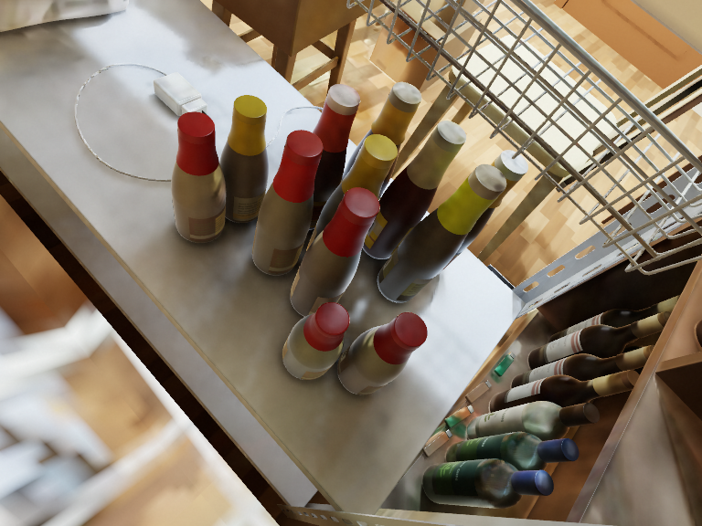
Let me know the depth of pixel (x=307, y=401).
=> 448 mm.
what's the gap in depth from the sauce bottle seen at (x=275, y=257) to the chair seen at (x=520, y=211)
=> 548 mm.
Is it pixel (x=701, y=250) or the white charger plug seen at (x=182, y=104) that's closer to the camera?
=> The white charger plug seen at (x=182, y=104).
